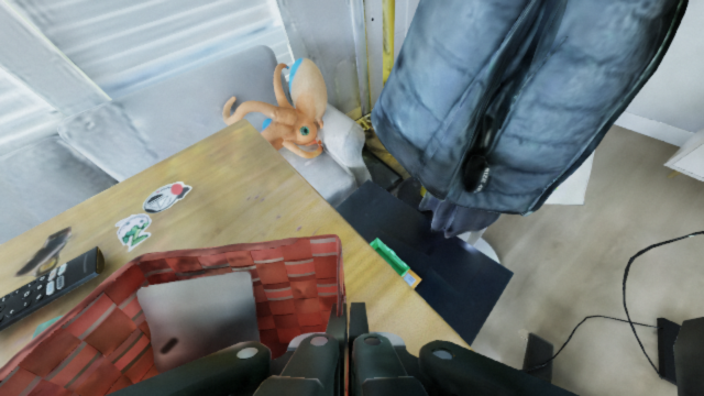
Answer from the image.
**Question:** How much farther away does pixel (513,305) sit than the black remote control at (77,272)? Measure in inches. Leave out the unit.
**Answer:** 29.4

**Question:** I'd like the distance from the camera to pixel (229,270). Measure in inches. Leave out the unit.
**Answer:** 5.5

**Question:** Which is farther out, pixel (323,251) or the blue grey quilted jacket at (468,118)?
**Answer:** blue grey quilted jacket at (468,118)

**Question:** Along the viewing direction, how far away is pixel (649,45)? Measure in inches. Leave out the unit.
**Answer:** 10.7

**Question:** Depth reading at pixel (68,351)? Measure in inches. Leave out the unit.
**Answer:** 4.0

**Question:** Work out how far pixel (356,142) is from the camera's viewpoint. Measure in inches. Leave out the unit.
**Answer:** 39.7

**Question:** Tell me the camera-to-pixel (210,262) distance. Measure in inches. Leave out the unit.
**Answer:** 5.4

